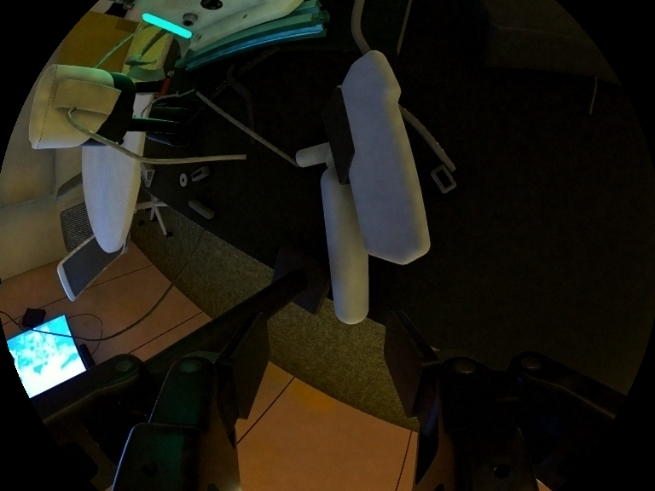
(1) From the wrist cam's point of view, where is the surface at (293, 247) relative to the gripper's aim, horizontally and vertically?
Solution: left by 3.2cm and up by 1.6cm
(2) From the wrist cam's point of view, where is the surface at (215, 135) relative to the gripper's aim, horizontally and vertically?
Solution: left by 13.8cm and up by 14.9cm
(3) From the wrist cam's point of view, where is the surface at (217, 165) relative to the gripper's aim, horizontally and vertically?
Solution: left by 13.4cm and up by 11.0cm
